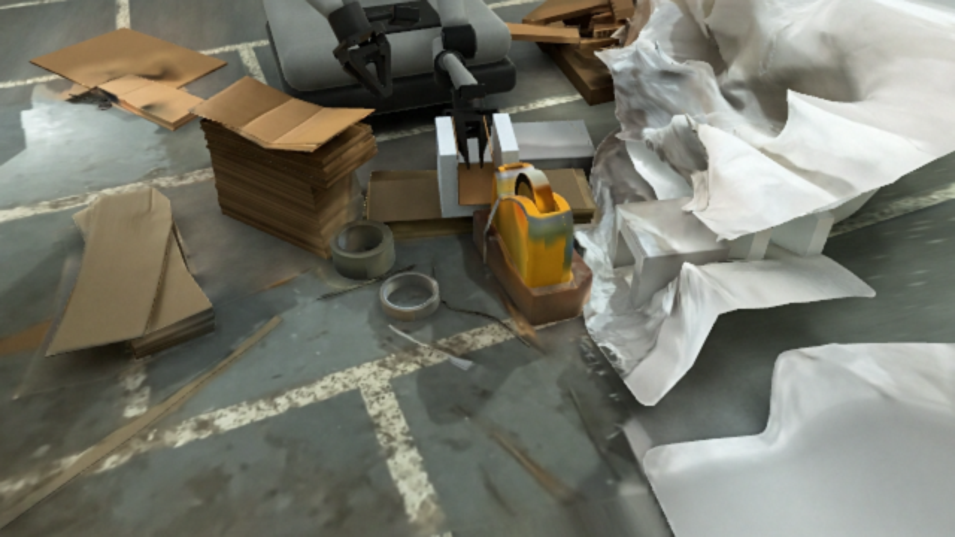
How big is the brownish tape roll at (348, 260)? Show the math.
True size ≈ 10.0 cm
Edges: (331, 255), (393, 244)
Size in the image = sqrt((393 - 331)^2 + (255 - 244)^2) = 63 px
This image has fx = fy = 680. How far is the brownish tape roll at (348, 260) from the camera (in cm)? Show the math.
Depth = focal length * true size / size in the image = 680 * 10.0 / 63 = 107.9 cm
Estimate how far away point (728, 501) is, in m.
0.772
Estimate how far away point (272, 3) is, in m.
1.520
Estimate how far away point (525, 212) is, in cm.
93.2
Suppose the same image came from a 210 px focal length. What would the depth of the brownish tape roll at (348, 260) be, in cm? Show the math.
Depth = focal length * true size / size in the image = 210 * 10.0 / 63 = 33.3 cm
